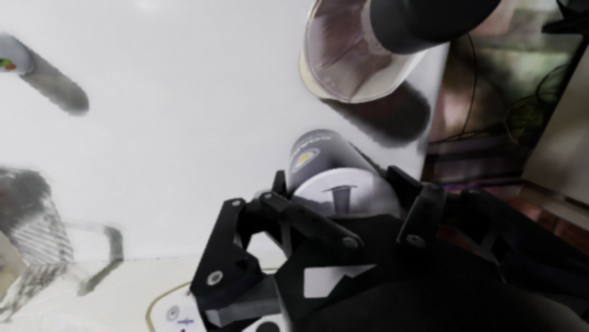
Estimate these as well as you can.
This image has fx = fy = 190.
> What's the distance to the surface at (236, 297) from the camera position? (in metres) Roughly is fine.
Estimated at 0.07 metres.
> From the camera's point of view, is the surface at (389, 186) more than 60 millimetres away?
Yes.
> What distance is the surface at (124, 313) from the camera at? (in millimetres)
It's about 278 millimetres away.
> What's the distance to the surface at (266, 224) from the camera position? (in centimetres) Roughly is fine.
It's 11 centimetres away.
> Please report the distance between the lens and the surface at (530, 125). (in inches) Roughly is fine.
It's roughly 46 inches from the lens.
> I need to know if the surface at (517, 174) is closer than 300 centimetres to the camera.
Yes.
